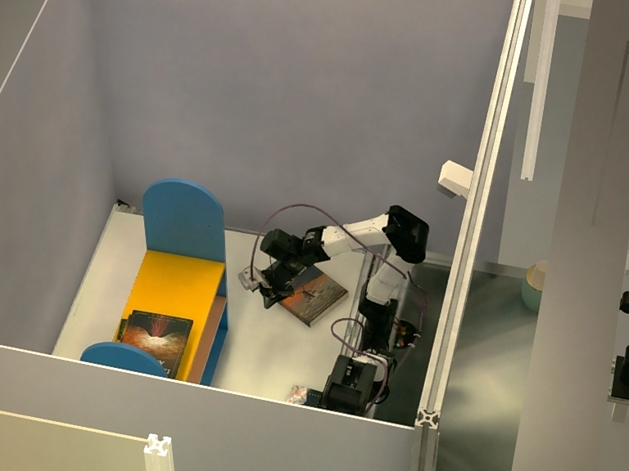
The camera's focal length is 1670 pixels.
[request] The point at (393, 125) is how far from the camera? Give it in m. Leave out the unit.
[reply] 4.21
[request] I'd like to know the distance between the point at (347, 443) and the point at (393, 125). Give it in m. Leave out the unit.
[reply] 1.29
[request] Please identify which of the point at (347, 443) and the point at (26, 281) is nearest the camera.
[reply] point at (347, 443)
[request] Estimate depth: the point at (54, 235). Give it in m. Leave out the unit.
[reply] 4.17
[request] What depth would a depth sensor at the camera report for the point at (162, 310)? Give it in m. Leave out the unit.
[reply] 4.03
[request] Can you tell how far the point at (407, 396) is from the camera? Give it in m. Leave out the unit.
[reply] 4.21
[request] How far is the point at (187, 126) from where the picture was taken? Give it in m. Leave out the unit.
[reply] 4.39
